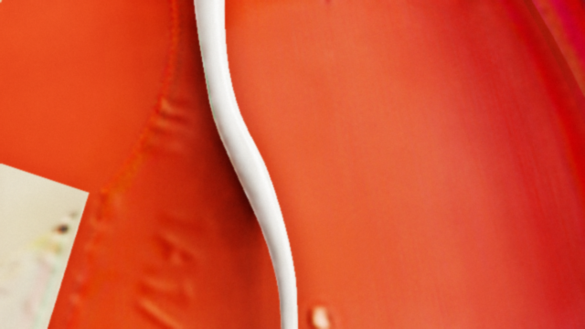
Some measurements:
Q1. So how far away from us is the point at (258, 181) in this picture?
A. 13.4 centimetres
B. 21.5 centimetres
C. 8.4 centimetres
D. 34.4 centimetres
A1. A

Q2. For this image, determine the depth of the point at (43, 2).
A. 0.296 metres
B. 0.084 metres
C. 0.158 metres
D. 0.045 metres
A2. C

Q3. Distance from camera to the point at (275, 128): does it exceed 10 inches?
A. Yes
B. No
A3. B

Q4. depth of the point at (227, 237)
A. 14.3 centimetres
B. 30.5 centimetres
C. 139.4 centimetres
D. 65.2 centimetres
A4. A

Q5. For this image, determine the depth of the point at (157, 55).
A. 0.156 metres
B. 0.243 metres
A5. A

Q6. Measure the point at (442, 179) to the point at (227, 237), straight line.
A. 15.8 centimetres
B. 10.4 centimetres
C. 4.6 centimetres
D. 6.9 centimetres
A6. D

